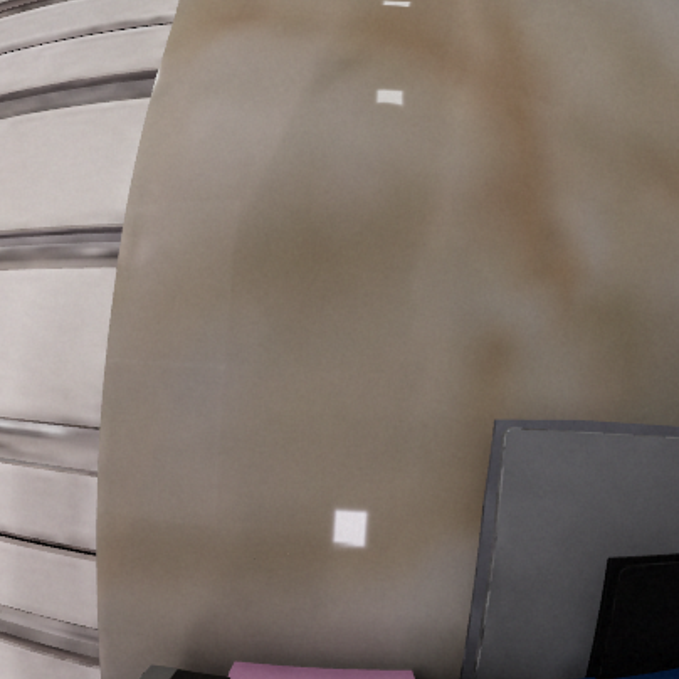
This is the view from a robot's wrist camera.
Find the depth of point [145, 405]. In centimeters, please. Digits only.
8.7
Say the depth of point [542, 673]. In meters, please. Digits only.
0.075
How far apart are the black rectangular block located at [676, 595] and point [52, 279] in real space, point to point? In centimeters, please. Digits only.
13.8
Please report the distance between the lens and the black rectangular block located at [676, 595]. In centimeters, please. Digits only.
7.4
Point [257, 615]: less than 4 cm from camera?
Nope
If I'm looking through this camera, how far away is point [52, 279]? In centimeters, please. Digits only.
9.2
